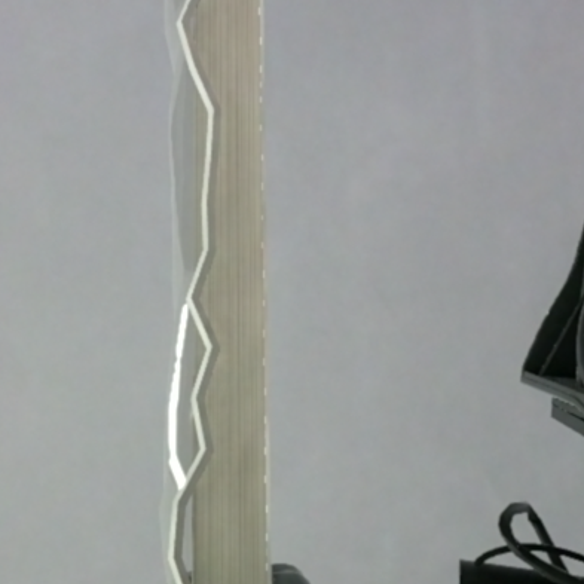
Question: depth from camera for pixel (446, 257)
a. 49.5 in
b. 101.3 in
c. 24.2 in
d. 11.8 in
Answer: c

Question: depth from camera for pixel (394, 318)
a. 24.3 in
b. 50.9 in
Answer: a

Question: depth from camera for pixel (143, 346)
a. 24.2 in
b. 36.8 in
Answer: a

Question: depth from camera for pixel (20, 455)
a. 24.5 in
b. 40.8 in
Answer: a

